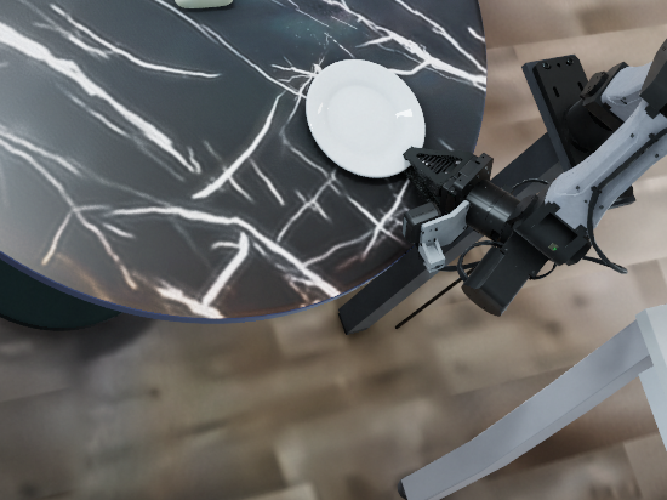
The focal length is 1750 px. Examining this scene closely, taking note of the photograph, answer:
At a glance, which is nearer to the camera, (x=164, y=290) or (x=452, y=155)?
(x=164, y=290)

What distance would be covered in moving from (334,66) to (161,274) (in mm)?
356

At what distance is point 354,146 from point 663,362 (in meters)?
0.454

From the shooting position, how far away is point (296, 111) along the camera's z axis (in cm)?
207.1

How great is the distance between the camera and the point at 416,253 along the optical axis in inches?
101.73

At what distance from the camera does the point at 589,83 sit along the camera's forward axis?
2.134 metres

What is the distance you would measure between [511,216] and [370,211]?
0.178 metres

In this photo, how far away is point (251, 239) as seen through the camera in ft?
6.511

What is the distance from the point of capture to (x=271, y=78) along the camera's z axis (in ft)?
6.805

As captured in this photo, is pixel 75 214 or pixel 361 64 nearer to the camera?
pixel 75 214

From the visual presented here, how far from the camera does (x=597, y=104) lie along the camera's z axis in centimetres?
207.0

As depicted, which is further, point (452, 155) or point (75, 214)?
point (452, 155)

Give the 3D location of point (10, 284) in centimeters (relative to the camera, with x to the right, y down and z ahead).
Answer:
(-48.1, 5.1, 261.9)

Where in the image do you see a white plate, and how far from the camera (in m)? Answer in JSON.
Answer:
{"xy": [351, 119], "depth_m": 2.093}

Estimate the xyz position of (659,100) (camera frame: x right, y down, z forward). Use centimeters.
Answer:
(33.5, -15.4, 178.8)

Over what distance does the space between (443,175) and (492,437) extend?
23.16 inches

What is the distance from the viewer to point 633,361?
2176mm

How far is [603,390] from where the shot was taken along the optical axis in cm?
225.6
